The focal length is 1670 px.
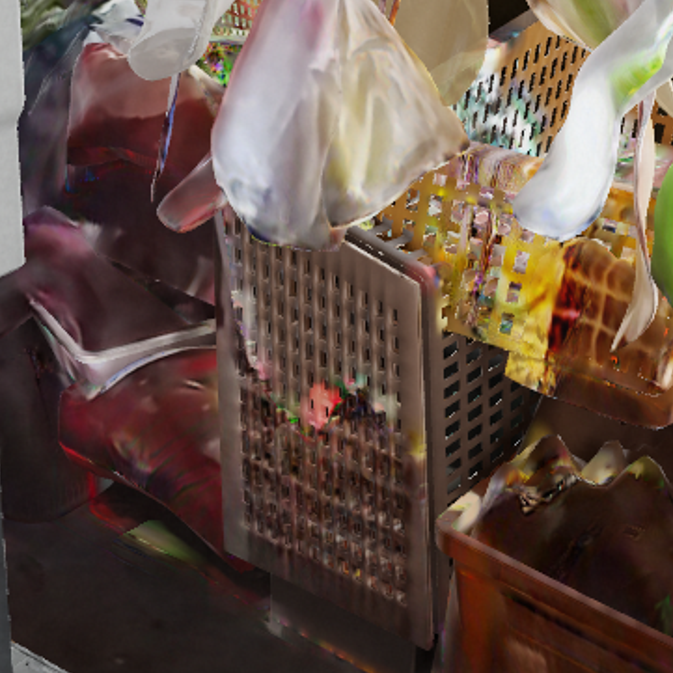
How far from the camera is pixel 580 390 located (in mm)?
1552

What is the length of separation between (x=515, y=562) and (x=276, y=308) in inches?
13.79

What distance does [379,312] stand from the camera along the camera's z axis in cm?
162.4

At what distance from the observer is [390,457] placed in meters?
1.674

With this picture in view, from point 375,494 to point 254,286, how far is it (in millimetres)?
247

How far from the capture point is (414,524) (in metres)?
1.688

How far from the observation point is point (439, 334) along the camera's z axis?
64.14 inches

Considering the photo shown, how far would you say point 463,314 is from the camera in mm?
1661

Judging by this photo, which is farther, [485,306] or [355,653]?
[355,653]

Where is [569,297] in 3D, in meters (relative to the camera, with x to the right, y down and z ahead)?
(0.214, -0.036, 1.531)

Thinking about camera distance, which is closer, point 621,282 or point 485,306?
point 621,282

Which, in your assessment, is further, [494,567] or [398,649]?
[398,649]

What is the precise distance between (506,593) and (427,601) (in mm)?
94

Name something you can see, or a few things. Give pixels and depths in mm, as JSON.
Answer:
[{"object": "brownish-grey crate", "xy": [312, 360], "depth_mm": 1696}]

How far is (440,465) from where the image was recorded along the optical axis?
5.531ft

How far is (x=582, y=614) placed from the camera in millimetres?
1589

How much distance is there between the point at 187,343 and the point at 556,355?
2.097ft

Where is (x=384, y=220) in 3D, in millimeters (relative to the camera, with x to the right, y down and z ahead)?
(48, -115, 1670)
